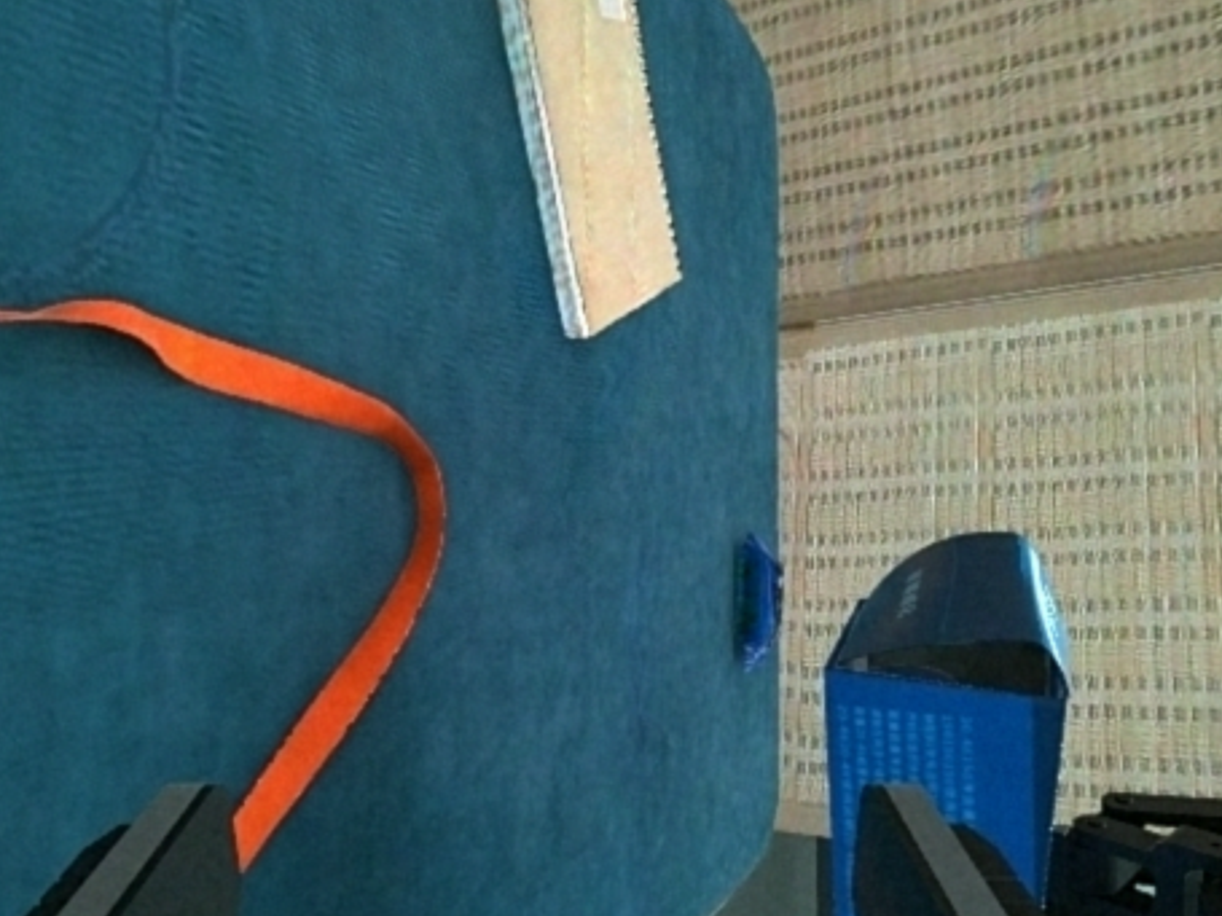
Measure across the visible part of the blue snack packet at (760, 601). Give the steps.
Real span ≈ 9.2 cm
Opposite edges: (758, 658), (763, 542)
Span in pixels = √((763 − 758)² + (658 − 542)²) = 116 px
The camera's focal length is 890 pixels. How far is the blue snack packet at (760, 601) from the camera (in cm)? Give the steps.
Distance = focal length × real span ÷ span in pixels = 890 × 9.2 ÷ 116 = 70.6 cm
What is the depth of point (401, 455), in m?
0.343
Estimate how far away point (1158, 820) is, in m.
0.263
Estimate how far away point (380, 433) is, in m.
0.332
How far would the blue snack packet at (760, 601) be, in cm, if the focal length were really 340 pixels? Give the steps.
Distance = focal length × real span ÷ span in pixels = 340 × 9.2 ÷ 116 = 27.0 cm
